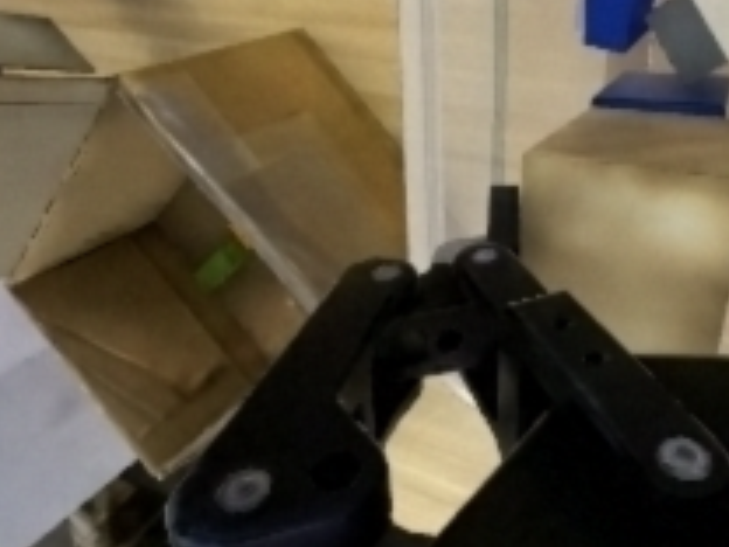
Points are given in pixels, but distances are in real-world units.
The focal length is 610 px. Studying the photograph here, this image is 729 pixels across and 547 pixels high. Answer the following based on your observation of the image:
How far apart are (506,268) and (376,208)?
214 millimetres

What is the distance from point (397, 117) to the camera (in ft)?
1.12

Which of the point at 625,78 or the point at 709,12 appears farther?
the point at 625,78

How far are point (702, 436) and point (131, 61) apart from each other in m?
0.47

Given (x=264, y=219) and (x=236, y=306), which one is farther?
(x=236, y=306)

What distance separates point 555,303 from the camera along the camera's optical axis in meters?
0.09

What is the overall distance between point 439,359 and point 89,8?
0.44 meters

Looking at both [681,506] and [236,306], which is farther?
[236,306]

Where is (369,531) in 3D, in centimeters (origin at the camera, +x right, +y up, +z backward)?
(0.2, -2.8, -7.8)

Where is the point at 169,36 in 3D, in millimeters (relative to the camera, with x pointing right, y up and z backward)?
(-122, 161, -422)

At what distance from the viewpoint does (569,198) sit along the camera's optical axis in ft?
0.44

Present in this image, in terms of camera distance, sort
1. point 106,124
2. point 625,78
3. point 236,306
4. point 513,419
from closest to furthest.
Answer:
point 513,419 → point 625,78 → point 106,124 → point 236,306

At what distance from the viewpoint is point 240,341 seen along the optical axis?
0.52 m

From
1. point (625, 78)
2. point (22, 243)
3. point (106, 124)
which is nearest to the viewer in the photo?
point (625, 78)

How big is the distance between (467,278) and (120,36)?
0.42 m

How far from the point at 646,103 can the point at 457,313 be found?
0.463ft

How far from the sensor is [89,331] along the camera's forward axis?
0.47 m

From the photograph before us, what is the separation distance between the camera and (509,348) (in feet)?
0.31

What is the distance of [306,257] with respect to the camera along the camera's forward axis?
28.6 centimetres

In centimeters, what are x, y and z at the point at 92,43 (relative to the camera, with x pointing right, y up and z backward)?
(-18.7, 17.1, -47.3)

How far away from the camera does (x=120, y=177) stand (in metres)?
0.39

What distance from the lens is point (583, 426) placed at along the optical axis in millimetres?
75
